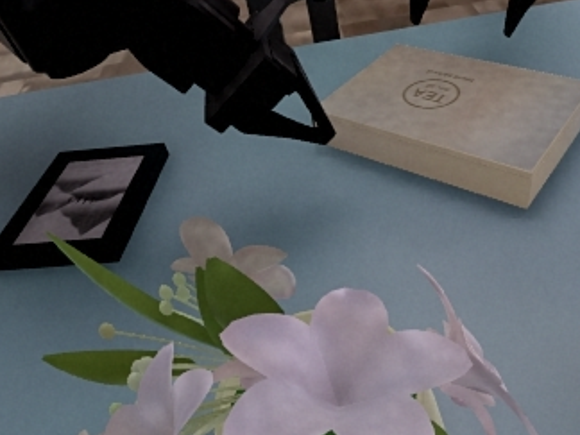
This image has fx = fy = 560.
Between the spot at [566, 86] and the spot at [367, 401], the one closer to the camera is the spot at [367, 401].
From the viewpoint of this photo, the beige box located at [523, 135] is 443 mm away.
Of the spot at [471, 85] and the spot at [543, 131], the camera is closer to the spot at [543, 131].
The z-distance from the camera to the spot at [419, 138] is 467 mm.
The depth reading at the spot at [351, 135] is 520 mm.
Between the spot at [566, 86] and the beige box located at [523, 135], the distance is 90 mm.
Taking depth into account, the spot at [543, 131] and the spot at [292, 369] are 359 mm apart.
